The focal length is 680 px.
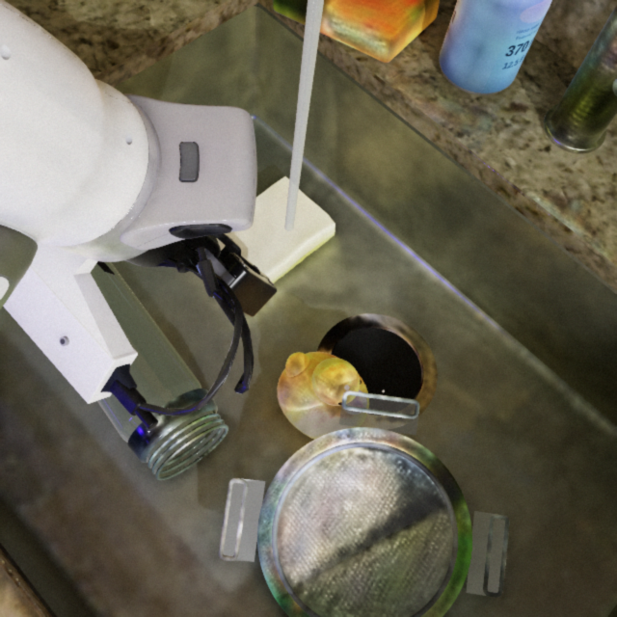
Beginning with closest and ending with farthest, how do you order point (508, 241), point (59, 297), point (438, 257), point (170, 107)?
point (170, 107) → point (59, 297) → point (508, 241) → point (438, 257)

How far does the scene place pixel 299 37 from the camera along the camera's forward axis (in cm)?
54.9

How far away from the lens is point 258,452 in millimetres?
535

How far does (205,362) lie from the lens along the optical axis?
0.565m

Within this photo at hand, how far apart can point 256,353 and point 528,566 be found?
269 millimetres

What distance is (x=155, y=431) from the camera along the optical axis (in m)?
0.469

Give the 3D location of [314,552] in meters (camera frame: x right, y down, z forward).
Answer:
(0.004, 0.171, 0.476)

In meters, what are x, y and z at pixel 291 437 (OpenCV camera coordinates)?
(-0.013, 0.103, 0.543)

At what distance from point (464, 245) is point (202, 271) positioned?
256 millimetres

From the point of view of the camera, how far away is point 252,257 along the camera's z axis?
587mm

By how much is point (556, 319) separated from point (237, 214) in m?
0.299

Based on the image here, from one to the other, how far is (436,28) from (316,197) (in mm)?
183

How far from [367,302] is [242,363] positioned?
12.5 centimetres

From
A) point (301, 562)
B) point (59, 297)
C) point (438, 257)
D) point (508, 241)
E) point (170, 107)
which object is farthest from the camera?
point (438, 257)

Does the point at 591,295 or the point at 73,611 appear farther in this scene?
the point at 591,295

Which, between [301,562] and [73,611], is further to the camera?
[301,562]

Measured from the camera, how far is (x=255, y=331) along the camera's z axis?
22.88 inches

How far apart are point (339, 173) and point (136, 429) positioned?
0.300m

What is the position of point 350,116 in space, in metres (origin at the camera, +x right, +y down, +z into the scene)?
(0.035, -0.159, 0.563)

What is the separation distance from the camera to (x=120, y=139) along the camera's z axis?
319 millimetres

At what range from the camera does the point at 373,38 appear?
502 millimetres

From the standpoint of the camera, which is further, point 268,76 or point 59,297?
point 268,76

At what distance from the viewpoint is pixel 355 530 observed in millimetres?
478
